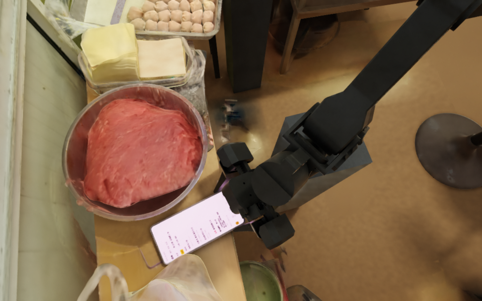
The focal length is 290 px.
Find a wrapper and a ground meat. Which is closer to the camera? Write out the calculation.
Wrapper: pixel (152, 59), depth ≈ 60.2 cm
Ground meat: pixel (138, 136), depth ≈ 49.0 cm
Depths: 49.0 < 60.2
Answer: ground meat
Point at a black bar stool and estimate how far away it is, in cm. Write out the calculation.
Location: (444, 158)
Endpoints: (448, 112), (448, 186)
Apparent size = 186 − 112 = 74 px
Real size ≈ 36.8 cm
Depth = focal length × real size ÷ apparent size = 290 × 36.8 ÷ 74 = 144.2 cm
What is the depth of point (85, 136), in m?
0.542
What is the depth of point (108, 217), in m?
0.460
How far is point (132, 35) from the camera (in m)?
0.572
